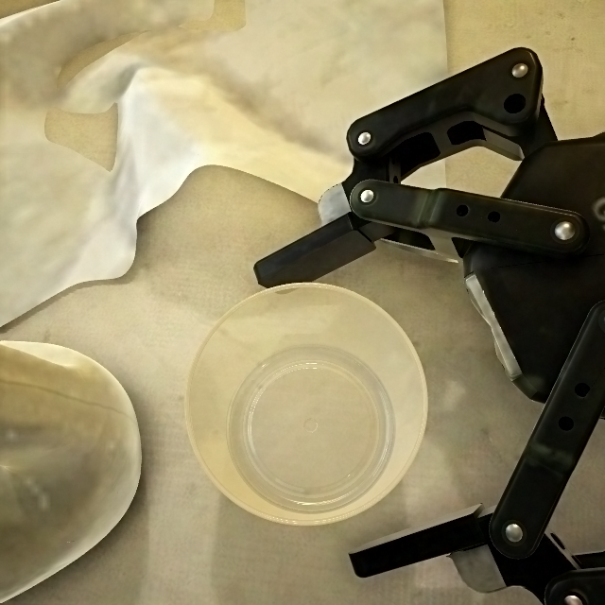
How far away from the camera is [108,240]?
0.783 feet

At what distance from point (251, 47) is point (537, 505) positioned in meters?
0.225

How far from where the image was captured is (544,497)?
141mm

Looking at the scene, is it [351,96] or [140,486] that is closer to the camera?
[140,486]

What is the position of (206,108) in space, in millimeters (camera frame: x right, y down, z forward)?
(-38, -77, 232)

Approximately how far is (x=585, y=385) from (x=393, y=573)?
97 millimetres

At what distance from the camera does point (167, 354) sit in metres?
0.224

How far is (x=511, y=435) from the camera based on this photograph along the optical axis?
0.208 metres

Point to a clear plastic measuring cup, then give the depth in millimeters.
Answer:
[310, 430], 209 millimeters

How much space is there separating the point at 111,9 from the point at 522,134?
0.202 meters

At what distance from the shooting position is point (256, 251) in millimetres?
236

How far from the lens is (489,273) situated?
0.160 meters

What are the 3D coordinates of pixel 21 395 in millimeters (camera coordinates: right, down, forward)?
(-61, 20, 127)

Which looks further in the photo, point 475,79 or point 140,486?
point 140,486

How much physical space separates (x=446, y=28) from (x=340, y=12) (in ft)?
0.164

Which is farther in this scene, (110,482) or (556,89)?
(556,89)

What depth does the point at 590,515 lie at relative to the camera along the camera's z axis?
19.8 centimetres

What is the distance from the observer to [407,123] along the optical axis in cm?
17.5
